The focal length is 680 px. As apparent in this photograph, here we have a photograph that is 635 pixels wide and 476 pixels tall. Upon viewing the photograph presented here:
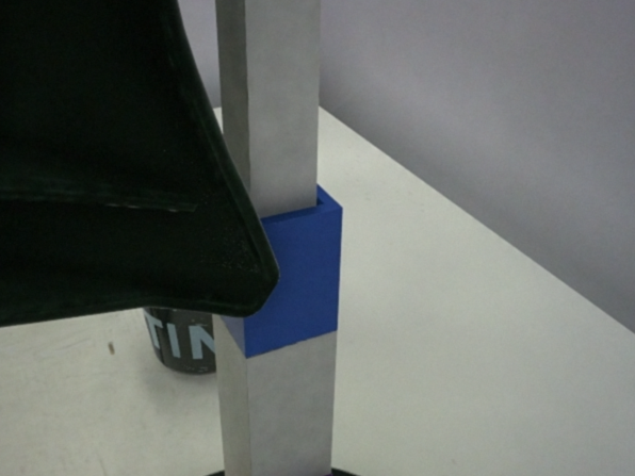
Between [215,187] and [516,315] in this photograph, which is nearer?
[215,187]

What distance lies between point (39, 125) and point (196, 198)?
30 mm

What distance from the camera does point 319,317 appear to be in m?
0.187

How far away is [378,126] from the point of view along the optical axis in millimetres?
827

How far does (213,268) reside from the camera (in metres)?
0.141

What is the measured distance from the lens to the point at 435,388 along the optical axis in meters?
0.465

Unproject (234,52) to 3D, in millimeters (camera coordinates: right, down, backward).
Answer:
(-18, -41, -151)

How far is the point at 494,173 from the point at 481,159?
0.023 metres

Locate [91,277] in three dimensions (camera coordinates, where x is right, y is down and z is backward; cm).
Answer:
(-4.2, 0.7, -12.7)

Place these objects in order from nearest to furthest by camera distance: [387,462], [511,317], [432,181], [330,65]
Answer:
[387,462] → [511,317] → [432,181] → [330,65]

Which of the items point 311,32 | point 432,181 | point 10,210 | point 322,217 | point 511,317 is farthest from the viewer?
point 432,181

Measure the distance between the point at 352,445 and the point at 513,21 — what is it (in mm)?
389

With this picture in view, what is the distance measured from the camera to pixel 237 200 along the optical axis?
0.131 meters

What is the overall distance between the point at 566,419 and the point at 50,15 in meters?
0.426

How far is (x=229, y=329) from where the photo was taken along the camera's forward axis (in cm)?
19.1

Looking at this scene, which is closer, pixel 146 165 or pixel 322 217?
pixel 146 165

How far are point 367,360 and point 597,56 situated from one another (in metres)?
0.290

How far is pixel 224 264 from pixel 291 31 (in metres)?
0.052

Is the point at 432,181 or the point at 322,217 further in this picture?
the point at 432,181

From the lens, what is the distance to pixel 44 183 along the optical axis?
0.331 ft

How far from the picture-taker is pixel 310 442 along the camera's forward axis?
0.213 meters

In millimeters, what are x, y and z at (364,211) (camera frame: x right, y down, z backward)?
(46, -26, -665)

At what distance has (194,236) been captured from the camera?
0.135 metres
